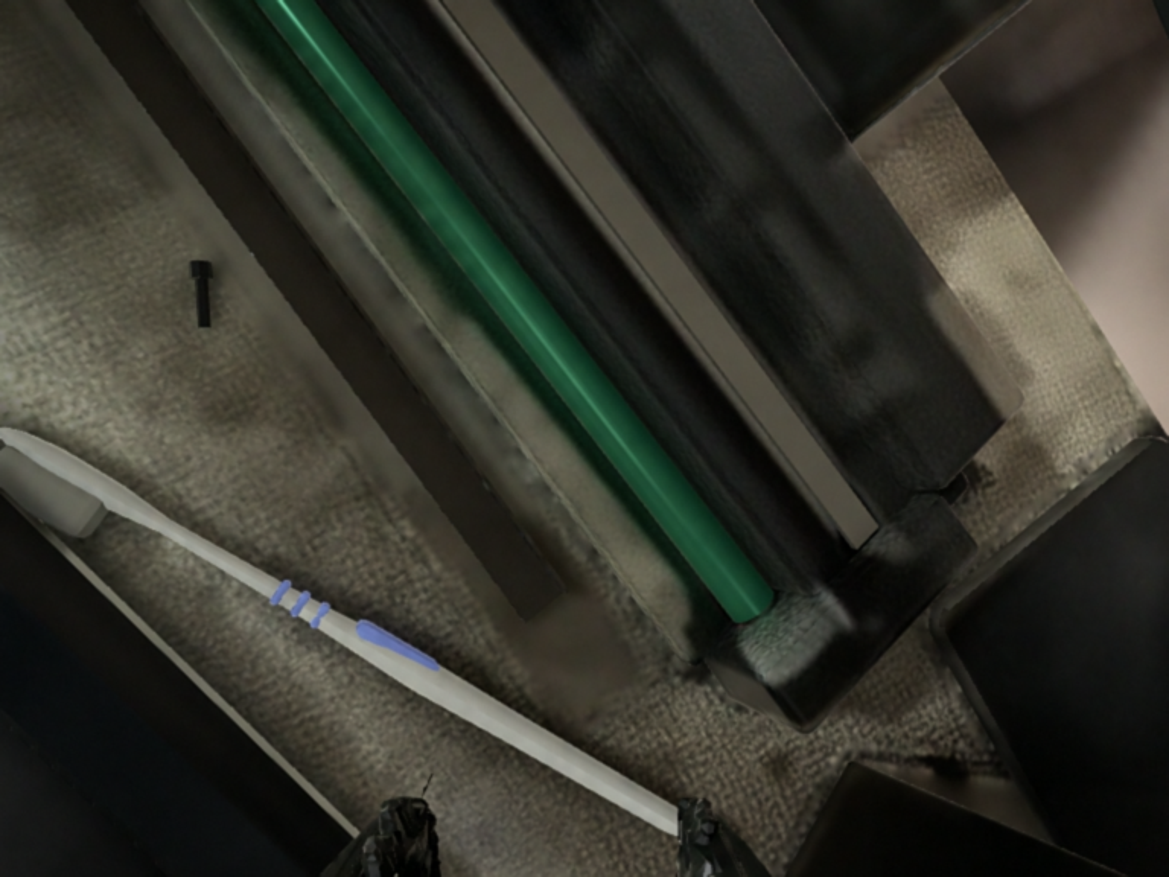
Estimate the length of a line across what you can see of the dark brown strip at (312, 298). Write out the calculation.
Actual span ≈ 1.4 cm
Opposite edges: (295, 312), (340, 278)
Apparent span = √((340 − 295)² + (312 − 278)²) = 56 px
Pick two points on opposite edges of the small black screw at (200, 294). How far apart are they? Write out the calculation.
Actual span ≈ 1.5 cm
Opposite edges: (200, 260), (200, 328)
Apparent span = 328 − 260 = 68 px
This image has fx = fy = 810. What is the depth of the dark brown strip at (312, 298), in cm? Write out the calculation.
Distance = focal length × actual span / apparent span = 810 × 1.4 / 56 = 20.2 cm
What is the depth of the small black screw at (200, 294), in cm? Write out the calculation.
Distance = focal length × actual span / apparent span = 810 × 1.5 / 68 = 17.9 cm
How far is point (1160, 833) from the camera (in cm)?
25.0
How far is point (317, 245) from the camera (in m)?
0.19
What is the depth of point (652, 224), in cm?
18.9
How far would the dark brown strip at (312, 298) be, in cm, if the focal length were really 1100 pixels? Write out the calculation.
Distance = focal length × actual span / apparent span = 1100 × 1.4 / 56 = 27.5 cm
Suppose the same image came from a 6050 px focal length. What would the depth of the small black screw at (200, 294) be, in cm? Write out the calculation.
Distance = focal length × actual span / apparent span = 6050 × 1.5 / 68 = 133.5 cm
